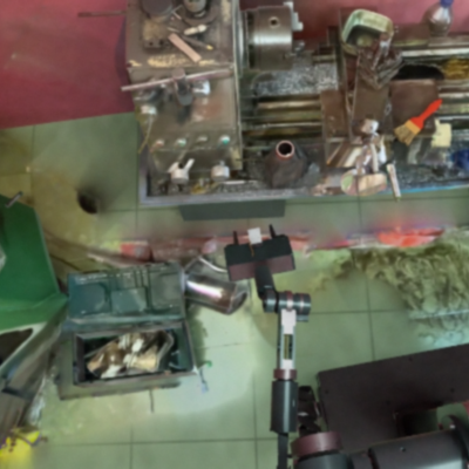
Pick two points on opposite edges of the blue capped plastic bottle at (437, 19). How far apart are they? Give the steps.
Physical size ≈ 7.5 cm
Edges: (424, 12), (451, 26)
Apparent size = √((451 - 424)² + (26 - 12)²) = 30 px
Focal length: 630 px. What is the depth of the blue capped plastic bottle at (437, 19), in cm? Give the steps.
Distance = focal length · physical size / apparent size = 630 · 7.5 / 30 = 157.5 cm
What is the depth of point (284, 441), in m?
1.194
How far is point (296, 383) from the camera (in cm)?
122.5
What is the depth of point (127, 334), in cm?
203.3
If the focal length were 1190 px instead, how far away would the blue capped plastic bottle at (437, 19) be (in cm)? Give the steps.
Distance = focal length · physical size / apparent size = 1190 · 7.5 / 30 = 297.5 cm
